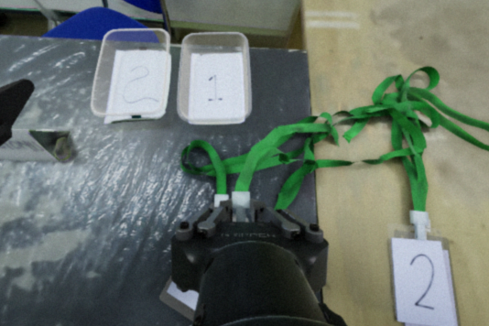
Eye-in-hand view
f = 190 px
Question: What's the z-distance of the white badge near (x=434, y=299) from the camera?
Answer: 25.5 cm.

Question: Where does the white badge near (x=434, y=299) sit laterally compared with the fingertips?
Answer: Right 25.9 cm.

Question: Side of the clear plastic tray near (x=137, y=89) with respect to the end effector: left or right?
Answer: Left.

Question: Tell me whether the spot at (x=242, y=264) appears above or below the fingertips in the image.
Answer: Below.

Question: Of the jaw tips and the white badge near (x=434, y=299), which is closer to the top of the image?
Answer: The jaw tips.

